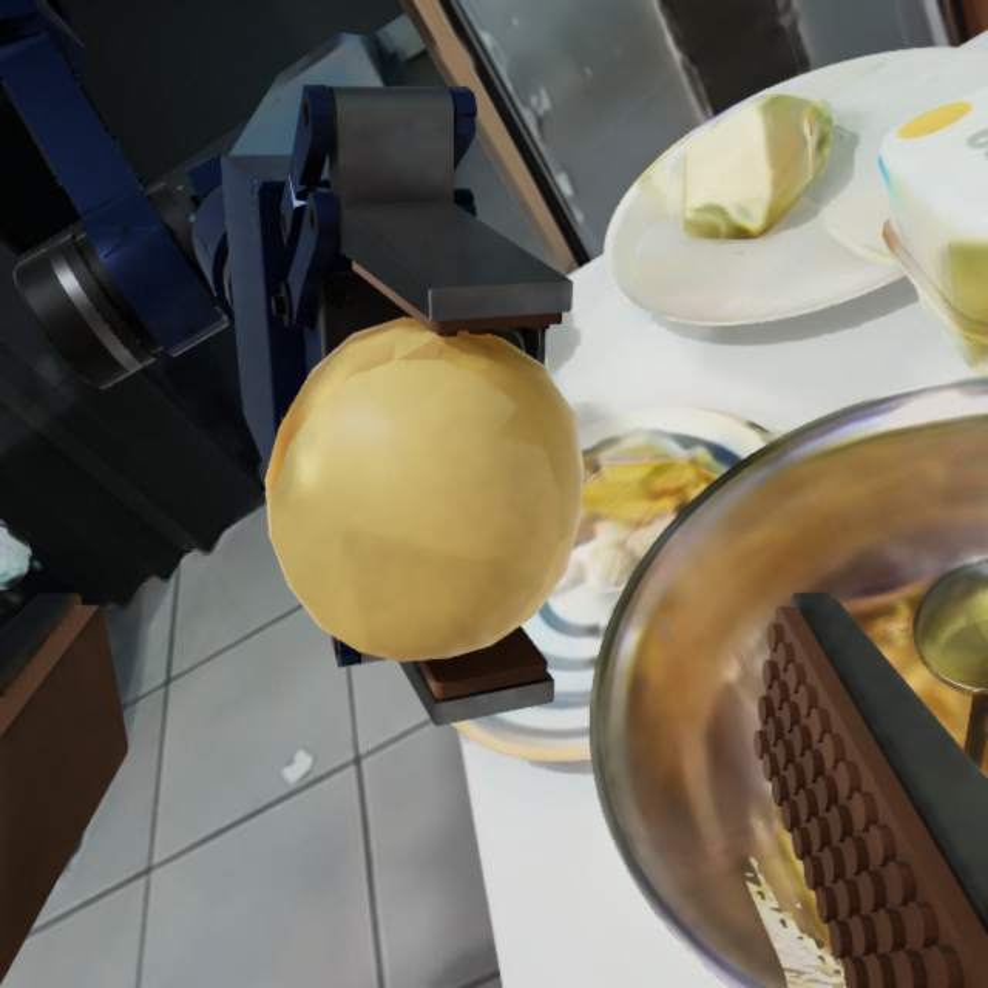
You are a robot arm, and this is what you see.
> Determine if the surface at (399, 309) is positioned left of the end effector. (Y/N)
Y.
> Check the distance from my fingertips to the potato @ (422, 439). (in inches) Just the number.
1
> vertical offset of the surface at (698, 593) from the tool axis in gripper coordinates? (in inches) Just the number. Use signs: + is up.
-4
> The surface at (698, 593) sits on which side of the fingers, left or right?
right
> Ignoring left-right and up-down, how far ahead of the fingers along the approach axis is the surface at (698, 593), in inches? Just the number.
8
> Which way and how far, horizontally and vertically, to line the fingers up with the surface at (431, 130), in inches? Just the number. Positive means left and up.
(0, 2)
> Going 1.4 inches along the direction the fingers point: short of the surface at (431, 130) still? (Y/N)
Y.
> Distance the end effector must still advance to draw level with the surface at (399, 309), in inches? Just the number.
4
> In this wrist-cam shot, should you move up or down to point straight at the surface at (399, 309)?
up
